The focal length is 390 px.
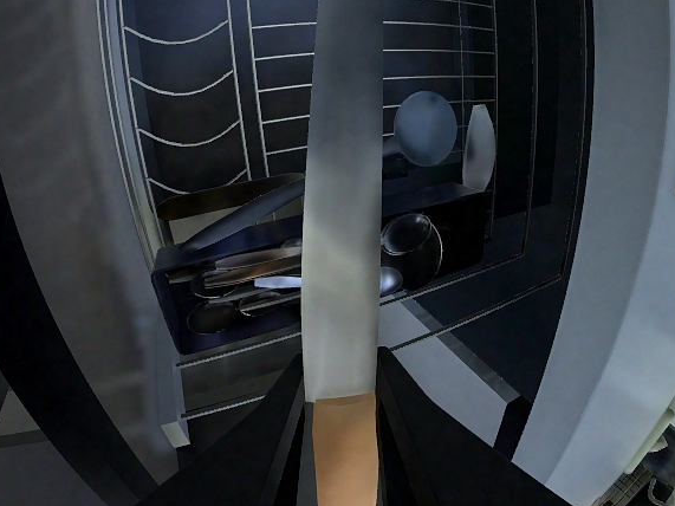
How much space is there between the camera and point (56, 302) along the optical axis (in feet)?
0.437

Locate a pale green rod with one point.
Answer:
(653, 439)

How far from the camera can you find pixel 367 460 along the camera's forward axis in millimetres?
113

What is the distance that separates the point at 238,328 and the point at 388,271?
0.152 meters

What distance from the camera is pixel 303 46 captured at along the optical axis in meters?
0.362

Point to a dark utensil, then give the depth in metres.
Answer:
(190, 208), 0.309 metres

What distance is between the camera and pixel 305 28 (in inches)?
13.96

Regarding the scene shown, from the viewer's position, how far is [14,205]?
0.357ft

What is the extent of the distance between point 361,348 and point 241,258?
0.230m

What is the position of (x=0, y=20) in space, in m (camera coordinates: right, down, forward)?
(-0.135, -0.091, 0.091)

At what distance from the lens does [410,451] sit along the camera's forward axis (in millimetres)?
61

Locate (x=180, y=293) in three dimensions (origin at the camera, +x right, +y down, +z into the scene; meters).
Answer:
(-0.153, 0.040, 0.355)

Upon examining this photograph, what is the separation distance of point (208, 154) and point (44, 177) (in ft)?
0.783

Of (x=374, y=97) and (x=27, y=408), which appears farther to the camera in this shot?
(x=27, y=408)

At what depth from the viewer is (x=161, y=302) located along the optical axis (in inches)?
11.71

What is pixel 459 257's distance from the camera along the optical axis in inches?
17.35

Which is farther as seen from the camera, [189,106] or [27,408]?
[189,106]

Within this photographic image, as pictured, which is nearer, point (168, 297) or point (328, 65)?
point (328, 65)
